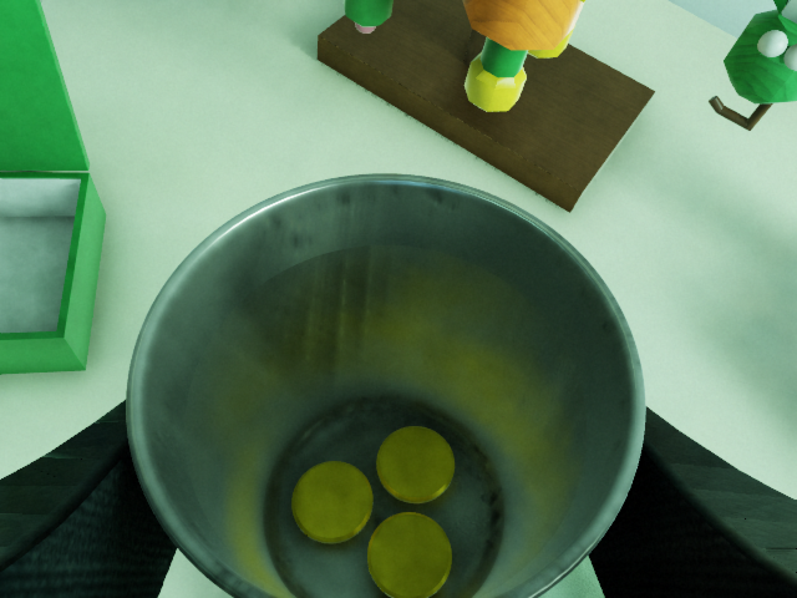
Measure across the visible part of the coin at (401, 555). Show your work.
Real size ≈ 2.0 cm
Endpoints: (367, 555), (452, 555)
Size in the image = 452 − 367 = 85 px
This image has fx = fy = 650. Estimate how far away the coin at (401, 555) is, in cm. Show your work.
Depth = focal length × real size ÷ size in the image = 650 × 2.0 ÷ 85 = 15.3 cm
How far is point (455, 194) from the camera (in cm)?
12.0
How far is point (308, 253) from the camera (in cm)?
12.8
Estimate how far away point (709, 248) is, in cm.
34.9
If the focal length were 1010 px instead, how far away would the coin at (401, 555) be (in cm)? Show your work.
Depth = focal length × real size ÷ size in the image = 1010 × 2.0 ÷ 85 = 23.8 cm
